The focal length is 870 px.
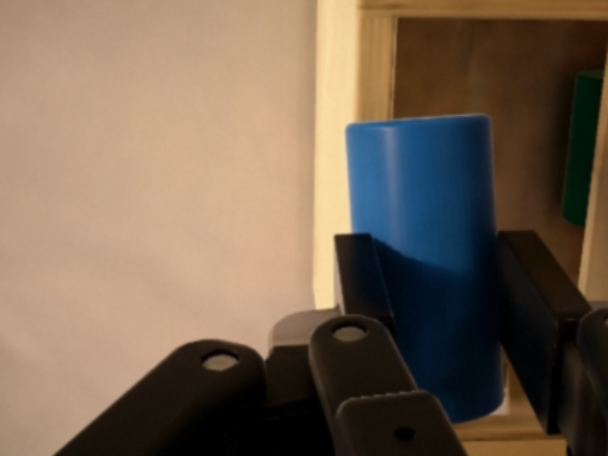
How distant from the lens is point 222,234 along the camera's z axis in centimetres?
36.7

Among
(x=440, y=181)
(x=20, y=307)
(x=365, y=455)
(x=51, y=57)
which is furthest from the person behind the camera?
(x=20, y=307)

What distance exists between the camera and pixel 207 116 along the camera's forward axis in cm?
34.9

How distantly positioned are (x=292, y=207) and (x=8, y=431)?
0.165 metres

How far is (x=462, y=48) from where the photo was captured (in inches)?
13.32

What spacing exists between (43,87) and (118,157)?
0.130 ft

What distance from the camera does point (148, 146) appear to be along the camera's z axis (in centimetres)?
35.2

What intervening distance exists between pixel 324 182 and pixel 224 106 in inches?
2.61

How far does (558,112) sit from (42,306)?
230 millimetres

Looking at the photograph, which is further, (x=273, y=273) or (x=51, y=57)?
(x=273, y=273)

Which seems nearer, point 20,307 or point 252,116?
point 252,116

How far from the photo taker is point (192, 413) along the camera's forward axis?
0.107m

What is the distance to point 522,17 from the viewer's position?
0.202m

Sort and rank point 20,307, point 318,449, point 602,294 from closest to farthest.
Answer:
point 318,449, point 602,294, point 20,307

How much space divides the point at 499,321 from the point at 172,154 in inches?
8.37

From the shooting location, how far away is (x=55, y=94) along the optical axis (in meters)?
0.343

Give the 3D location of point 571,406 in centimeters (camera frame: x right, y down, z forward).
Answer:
(4.0, 2.7, 13.2)

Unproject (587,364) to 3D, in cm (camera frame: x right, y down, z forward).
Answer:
(3.9, 1.9, 12.0)

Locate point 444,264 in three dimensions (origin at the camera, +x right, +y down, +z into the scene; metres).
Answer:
(0.026, 0.007, 0.160)

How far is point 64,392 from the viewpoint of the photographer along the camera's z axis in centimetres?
38.8

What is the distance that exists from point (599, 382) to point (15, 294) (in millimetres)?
304

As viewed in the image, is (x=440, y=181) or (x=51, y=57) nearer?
(x=440, y=181)

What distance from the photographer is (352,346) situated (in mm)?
119
